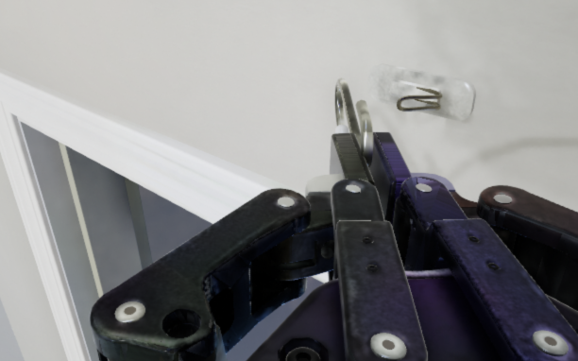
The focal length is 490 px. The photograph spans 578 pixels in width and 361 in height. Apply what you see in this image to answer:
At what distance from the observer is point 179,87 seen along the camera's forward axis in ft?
1.137

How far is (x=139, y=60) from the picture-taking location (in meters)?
0.367

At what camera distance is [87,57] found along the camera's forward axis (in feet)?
1.371

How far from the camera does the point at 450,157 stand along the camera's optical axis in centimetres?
22.7

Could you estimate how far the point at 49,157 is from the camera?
0.640 m

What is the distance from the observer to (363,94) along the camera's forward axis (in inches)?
9.71

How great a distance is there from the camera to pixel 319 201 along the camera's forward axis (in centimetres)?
13.3

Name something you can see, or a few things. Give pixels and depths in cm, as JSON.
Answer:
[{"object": "metal hook", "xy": [364, 119], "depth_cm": 15.0}, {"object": "wall hook", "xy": [410, 92], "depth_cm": 22.2}]

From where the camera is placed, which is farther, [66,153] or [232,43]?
[66,153]

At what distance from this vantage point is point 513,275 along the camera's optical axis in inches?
3.56

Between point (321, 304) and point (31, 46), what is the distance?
495mm

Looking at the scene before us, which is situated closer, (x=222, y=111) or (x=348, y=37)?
(x=348, y=37)

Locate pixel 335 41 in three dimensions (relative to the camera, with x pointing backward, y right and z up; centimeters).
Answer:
(-24.5, 2.3, 6.9)

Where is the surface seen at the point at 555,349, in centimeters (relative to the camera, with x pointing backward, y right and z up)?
(-7.4, 4.0, -2.5)

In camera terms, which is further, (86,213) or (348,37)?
(86,213)

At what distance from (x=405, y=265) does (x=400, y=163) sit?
33 millimetres

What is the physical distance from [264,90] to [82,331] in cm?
63.7

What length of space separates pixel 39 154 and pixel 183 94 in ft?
1.231
